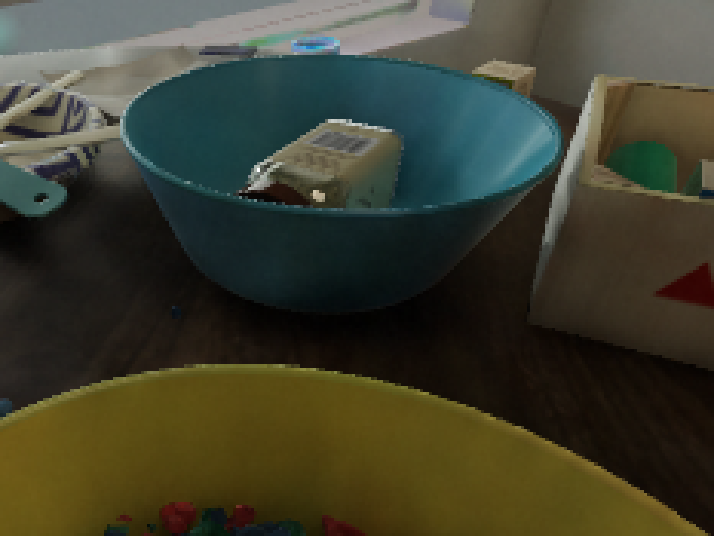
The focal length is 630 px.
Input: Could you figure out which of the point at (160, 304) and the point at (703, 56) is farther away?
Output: The point at (703, 56).
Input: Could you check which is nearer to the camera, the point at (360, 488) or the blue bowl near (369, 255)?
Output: The point at (360, 488).
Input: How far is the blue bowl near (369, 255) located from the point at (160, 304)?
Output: ~0.095 m.
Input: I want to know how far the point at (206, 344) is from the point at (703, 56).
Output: ~1.620 m.
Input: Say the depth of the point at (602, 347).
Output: ~0.287 m.
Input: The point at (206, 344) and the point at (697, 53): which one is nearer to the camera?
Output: The point at (206, 344).
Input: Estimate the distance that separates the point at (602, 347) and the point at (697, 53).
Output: ~1.532 m.
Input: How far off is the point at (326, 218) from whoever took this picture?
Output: ~0.212 m.
